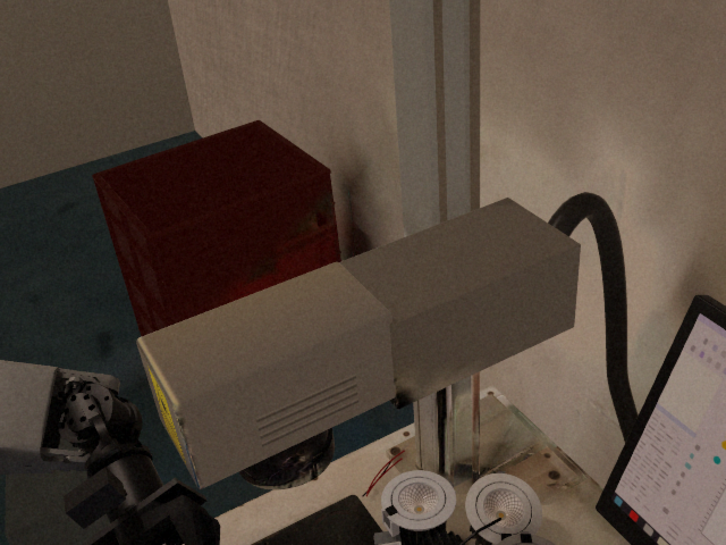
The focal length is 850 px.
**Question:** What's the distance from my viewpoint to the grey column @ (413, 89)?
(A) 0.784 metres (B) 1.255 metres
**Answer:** (A)

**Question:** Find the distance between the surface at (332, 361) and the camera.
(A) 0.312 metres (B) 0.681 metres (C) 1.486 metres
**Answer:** (B)

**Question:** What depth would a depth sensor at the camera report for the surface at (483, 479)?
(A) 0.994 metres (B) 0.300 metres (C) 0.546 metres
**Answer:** (A)

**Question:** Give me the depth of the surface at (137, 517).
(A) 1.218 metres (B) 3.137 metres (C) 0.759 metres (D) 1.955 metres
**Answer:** (C)

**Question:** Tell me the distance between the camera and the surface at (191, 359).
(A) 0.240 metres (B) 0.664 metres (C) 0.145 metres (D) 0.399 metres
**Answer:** (B)

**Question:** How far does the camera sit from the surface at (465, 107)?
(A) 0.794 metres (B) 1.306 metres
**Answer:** (A)

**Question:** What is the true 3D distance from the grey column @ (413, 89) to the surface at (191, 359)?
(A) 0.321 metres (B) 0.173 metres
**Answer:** (A)

